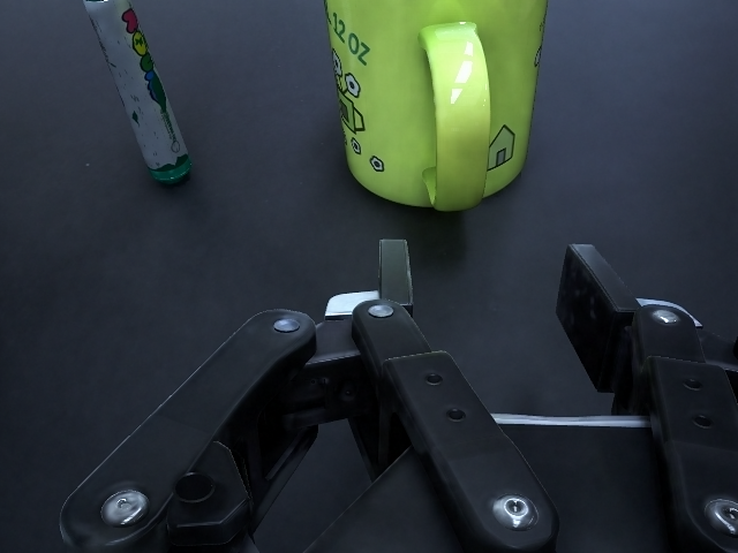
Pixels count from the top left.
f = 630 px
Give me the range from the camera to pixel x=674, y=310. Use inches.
5.1 in

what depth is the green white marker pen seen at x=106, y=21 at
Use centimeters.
23.8 cm

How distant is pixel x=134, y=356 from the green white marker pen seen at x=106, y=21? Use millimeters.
127 mm

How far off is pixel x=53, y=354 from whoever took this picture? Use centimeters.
23.1 cm

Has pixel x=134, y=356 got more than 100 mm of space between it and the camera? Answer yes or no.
Yes

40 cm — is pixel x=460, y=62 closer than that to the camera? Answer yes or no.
Yes

